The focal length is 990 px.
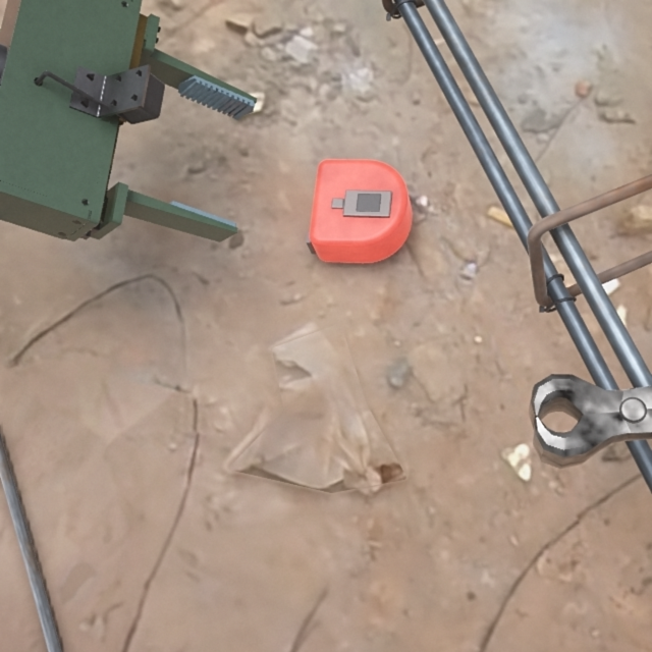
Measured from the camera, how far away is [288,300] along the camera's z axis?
0.706m

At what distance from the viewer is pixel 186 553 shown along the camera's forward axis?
653mm

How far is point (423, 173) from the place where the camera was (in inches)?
28.35

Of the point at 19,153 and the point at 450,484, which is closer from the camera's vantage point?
the point at 19,153

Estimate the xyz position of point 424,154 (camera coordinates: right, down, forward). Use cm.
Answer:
(7.2, -12.6, 72.5)

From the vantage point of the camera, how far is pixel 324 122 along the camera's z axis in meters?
0.752

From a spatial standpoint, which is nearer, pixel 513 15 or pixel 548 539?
pixel 548 539

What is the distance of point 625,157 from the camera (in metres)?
0.695

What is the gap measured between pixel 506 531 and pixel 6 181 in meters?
0.368

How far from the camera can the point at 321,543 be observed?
0.643m

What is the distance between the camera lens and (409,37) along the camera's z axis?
76.0 centimetres

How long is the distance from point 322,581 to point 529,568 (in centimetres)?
13.1

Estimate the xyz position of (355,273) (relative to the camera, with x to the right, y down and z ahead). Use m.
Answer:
(0.021, -0.037, 0.706)

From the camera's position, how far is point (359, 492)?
652 mm

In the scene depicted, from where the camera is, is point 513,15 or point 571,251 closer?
point 571,251

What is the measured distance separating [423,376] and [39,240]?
315mm

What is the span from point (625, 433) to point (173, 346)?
40.5cm
